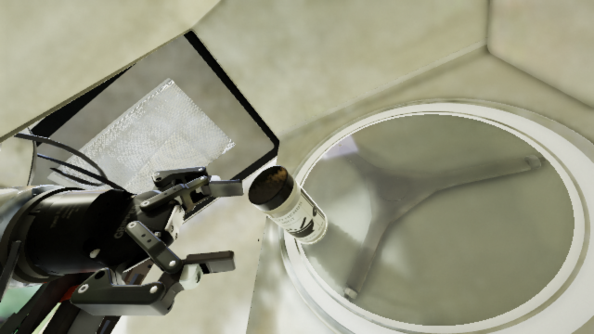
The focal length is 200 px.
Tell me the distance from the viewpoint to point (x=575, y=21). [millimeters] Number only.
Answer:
157
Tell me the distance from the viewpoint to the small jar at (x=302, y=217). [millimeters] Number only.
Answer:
191
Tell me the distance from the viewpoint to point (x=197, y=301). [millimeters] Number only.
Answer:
321
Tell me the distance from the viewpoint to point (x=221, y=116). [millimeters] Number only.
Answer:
360
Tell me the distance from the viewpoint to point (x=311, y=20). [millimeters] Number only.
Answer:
259
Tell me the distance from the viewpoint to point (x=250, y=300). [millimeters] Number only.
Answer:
275
